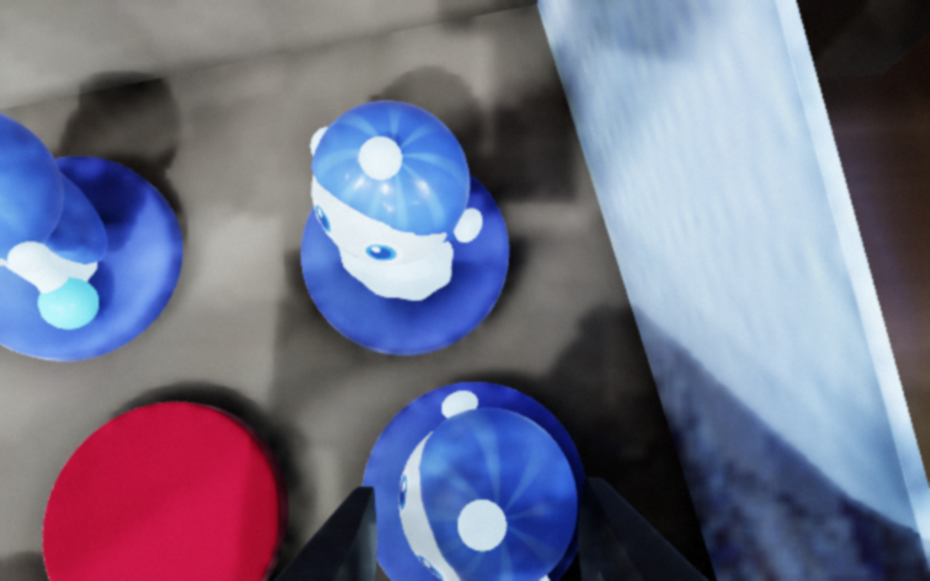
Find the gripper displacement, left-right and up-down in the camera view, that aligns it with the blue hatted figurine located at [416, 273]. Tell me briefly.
Roughly 1.2 centimetres left and 3.0 centimetres up.
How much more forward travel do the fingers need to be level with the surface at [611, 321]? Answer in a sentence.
I'd say 4.2 centimetres.
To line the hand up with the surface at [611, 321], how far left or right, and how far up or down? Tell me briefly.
3.0 centimetres right and 1.4 centimetres up, roughly.
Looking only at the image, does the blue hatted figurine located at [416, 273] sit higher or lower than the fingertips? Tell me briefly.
The blue hatted figurine located at [416, 273] is higher in the image.
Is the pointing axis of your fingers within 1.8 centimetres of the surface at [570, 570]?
no
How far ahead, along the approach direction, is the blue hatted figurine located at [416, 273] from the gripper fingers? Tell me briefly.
About 3.2 centimetres, forward only.
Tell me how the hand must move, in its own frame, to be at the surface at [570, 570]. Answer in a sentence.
Move the gripper 1.9 centimetres right, 2.5 centimetres down and 1.0 centimetres forward.
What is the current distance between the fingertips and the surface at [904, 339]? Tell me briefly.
Looks like 10.5 centimetres.
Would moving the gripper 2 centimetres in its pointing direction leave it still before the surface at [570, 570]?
no
